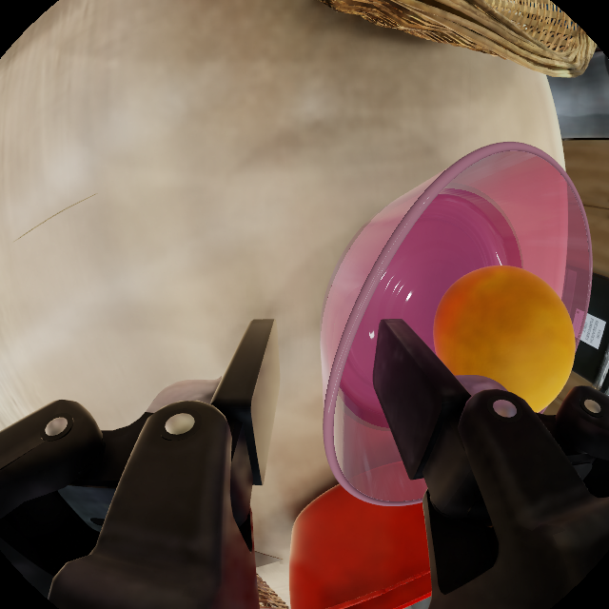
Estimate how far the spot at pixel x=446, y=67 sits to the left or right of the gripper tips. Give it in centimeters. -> right: 5.5 centimeters
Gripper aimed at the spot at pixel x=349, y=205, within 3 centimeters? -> no
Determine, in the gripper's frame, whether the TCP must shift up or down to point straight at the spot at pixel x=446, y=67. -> up
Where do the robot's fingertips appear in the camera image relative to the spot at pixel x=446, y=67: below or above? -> below
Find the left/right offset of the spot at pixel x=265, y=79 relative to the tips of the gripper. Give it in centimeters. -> left: 1.9 centimeters
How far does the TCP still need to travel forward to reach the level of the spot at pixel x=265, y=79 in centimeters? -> about 1.7 centimeters
